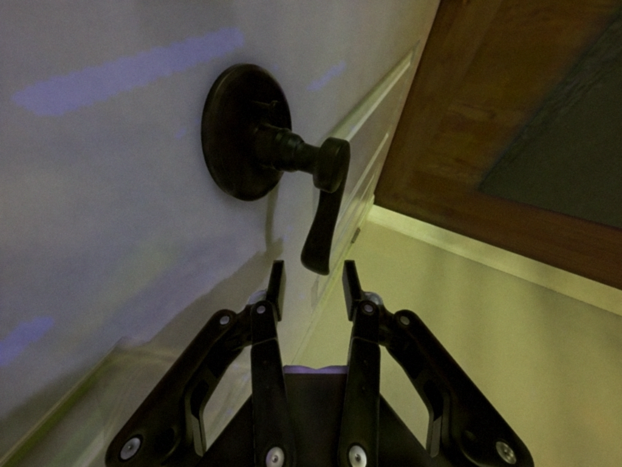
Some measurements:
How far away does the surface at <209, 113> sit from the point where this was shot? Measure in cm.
7.6
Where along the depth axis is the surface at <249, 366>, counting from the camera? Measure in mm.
262
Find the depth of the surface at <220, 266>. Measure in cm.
12.1
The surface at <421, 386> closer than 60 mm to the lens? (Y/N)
N
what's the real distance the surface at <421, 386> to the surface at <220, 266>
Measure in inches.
4.9
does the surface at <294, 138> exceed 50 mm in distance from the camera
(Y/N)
Y
